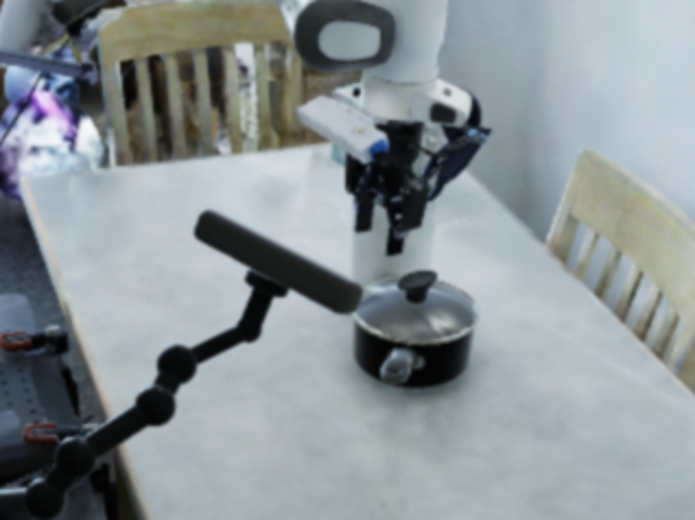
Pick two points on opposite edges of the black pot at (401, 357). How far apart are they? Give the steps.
Real size ≈ 15.7 cm
Edges: (352, 353), (469, 361)
Size in the image = √((469 - 352)² + (361 - 353)²) = 117 px
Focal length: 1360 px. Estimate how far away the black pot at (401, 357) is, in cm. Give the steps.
Depth = focal length · real size / size in the image = 1360 · 15.7 / 117 = 182.5 cm
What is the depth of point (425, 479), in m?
1.642
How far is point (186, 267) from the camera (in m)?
2.060
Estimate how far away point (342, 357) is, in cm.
186.4
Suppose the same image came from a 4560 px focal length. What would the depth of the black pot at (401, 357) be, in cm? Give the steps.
Depth = focal length · real size / size in the image = 4560 · 15.7 / 117 = 611.9 cm
